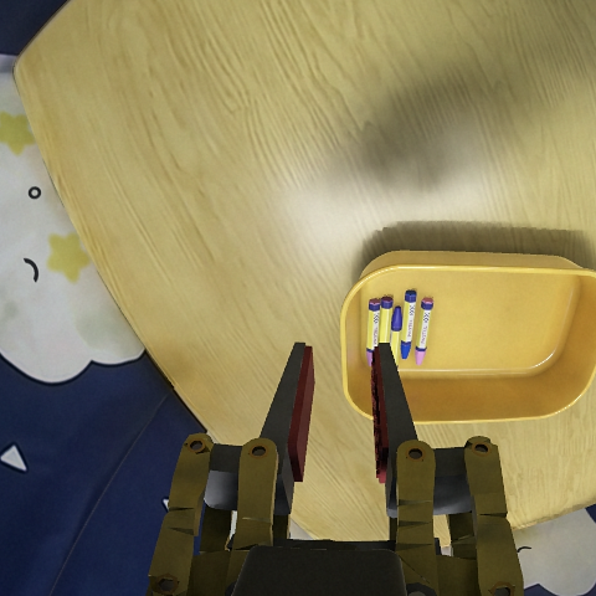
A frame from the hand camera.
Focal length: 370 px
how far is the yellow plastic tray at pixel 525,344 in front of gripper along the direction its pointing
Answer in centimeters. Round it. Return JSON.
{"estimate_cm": 17}
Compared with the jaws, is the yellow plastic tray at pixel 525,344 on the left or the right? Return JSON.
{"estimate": "right"}
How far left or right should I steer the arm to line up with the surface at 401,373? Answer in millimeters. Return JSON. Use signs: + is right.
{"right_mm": 56}
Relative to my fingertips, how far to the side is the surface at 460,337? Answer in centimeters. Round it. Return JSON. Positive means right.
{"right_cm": 11}
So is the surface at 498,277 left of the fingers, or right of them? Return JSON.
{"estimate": "right"}
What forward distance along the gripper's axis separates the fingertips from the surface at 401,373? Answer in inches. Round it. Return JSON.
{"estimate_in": 7}
